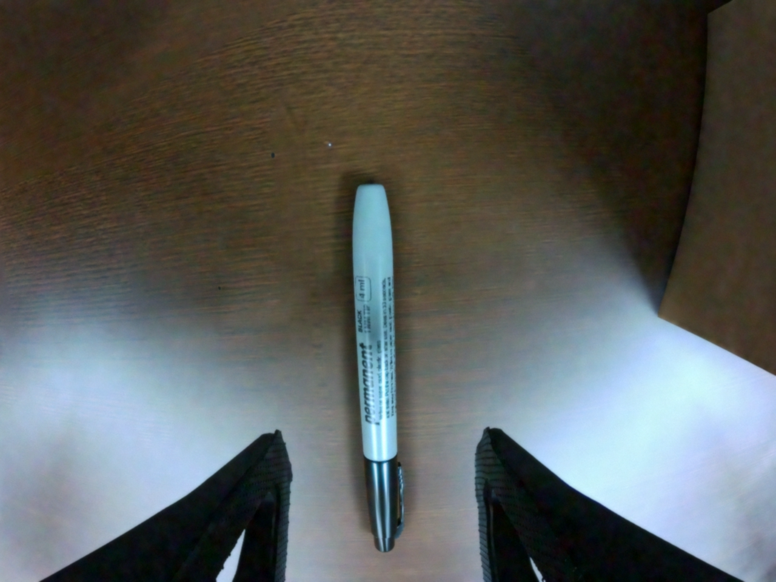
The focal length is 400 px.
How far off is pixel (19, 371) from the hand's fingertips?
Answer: Roughly 0.184 m
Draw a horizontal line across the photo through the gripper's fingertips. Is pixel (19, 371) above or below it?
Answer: Above
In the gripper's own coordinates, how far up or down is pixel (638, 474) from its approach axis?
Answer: Down: 0.058 m
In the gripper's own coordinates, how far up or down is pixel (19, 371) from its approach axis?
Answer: Down: 0.017 m
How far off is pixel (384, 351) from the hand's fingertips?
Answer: Roughly 0.031 m
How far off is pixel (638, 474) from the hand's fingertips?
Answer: Roughly 0.129 m
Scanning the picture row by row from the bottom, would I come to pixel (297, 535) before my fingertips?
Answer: Yes
